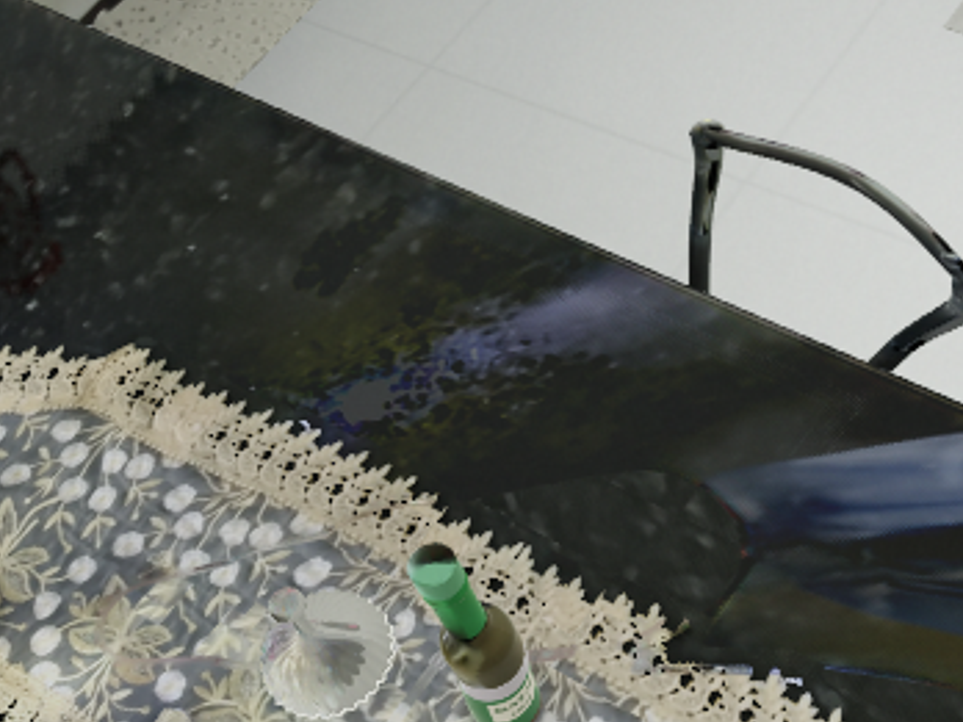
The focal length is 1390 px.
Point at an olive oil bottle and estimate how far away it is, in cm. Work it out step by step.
Location: (496, 687)
Edges: (454, 672), (521, 639)
Span in the image = √((521 − 454)² + (672 − 639)²) = 75 px
Real span ≈ 5.1 cm
Depth = focal length × real span / span in the image = 1390 × 5.1 / 75 = 94.5 cm
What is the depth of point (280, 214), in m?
1.359
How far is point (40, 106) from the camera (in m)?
1.506
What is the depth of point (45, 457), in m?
1.256
